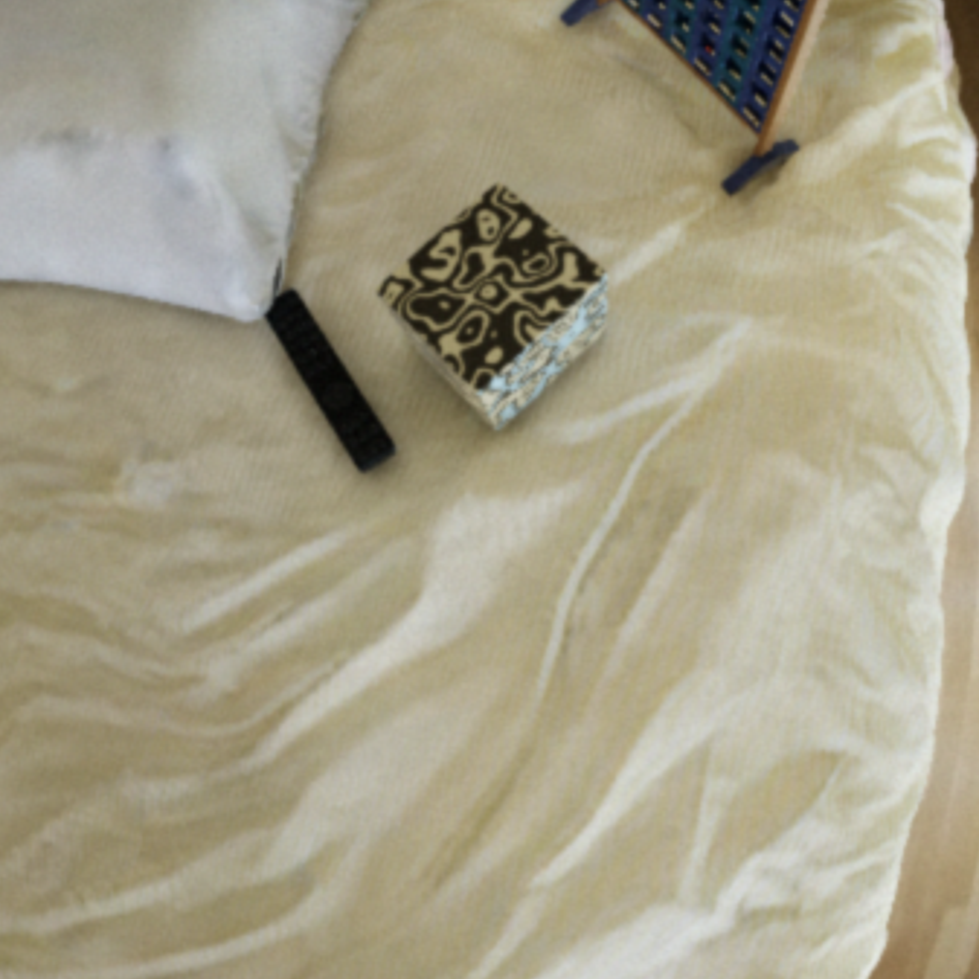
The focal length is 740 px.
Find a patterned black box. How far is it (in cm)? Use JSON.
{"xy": [477, 277], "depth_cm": 52.7}
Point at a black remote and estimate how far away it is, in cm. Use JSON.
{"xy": [376, 445], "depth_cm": 58.3}
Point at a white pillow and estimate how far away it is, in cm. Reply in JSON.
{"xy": [167, 56], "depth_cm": 55.6}
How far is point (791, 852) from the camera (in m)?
0.46
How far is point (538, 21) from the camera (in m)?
0.73
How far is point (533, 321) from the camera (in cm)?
51.0
